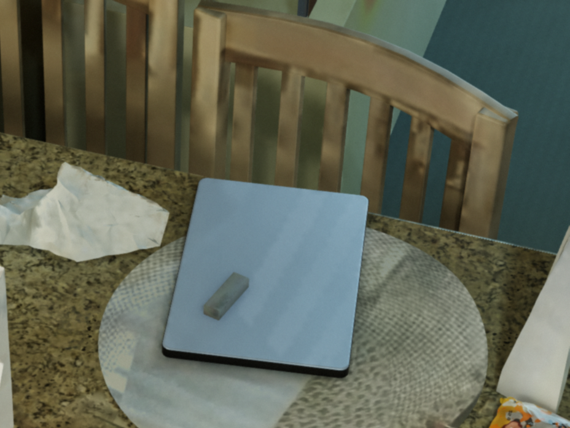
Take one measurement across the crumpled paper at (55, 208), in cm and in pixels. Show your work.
True span ≈ 9.8 cm
Endpoints: (49, 250), (63, 163)
Apparent span = √((63 - 49)² + (250 - 163)²) = 88 px
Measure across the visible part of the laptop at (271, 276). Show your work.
True span ≈ 20.0 cm
Endpoints: (179, 266), (358, 287)
Apparent span = √((358 - 179)² + (287 - 266)²) = 180 px
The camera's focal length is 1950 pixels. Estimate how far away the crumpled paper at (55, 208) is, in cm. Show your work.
Depth = focal length · true span / apparent span = 1950 · 9.8 / 88 = 217.2 cm
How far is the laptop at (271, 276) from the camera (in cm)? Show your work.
Depth = focal length · true span / apparent span = 1950 · 20.0 / 180 = 216.7 cm
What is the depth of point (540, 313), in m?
1.956
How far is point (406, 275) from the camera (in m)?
2.182
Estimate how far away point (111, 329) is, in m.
2.101
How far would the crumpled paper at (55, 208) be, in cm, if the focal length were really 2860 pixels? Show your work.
Depth = focal length · true span / apparent span = 2860 · 9.8 / 88 = 318.5 cm
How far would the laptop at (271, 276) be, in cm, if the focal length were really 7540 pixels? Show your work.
Depth = focal length · true span / apparent span = 7540 · 20.0 / 180 = 837.8 cm
